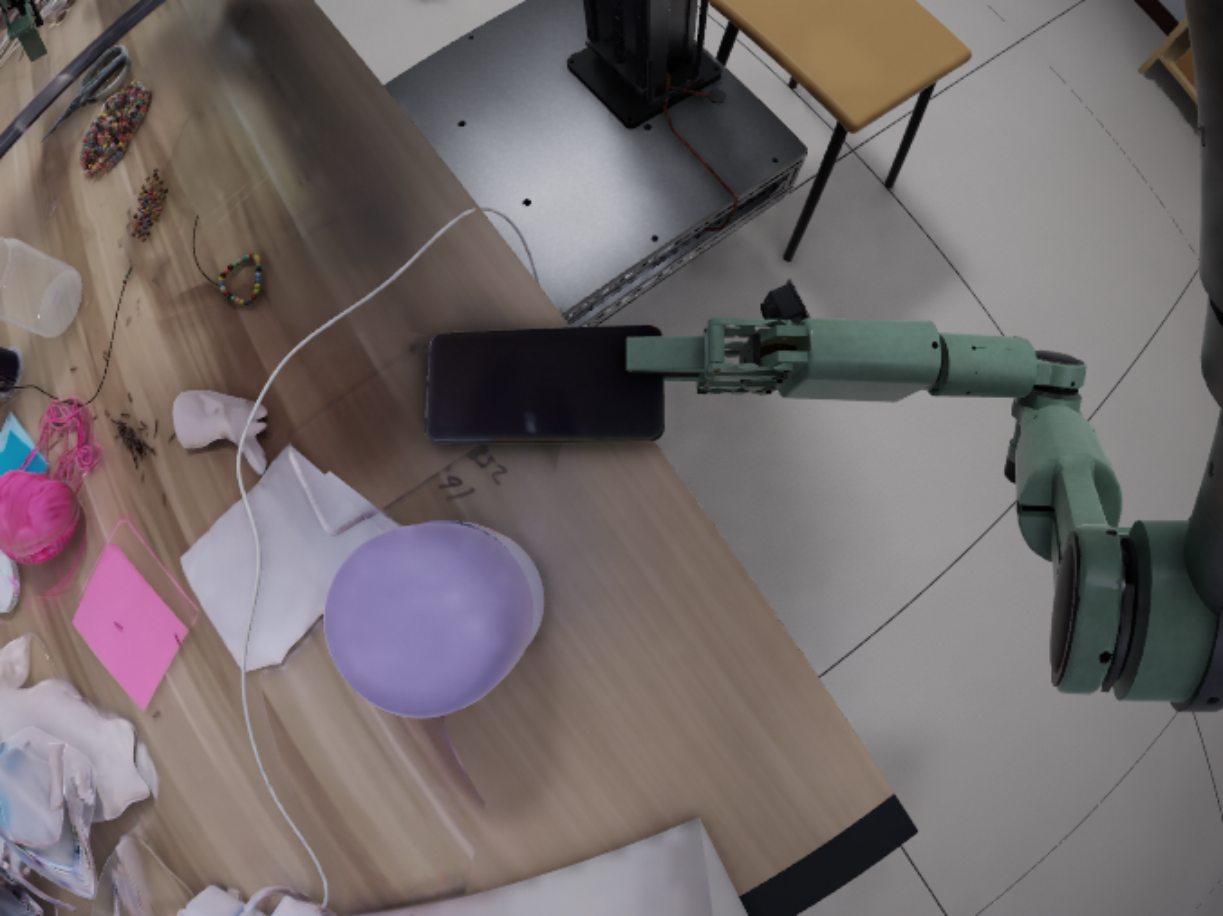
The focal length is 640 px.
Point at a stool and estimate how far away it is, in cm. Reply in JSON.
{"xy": [858, 60], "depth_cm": 76.2}
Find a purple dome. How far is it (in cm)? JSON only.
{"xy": [447, 627], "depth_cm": 28.2}
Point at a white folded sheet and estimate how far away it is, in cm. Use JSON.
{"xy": [300, 562], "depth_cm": 44.5}
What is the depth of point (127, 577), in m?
0.465
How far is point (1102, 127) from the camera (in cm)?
113.8
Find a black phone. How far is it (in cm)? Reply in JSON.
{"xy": [461, 389], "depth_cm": 44.2}
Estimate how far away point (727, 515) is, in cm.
112.2
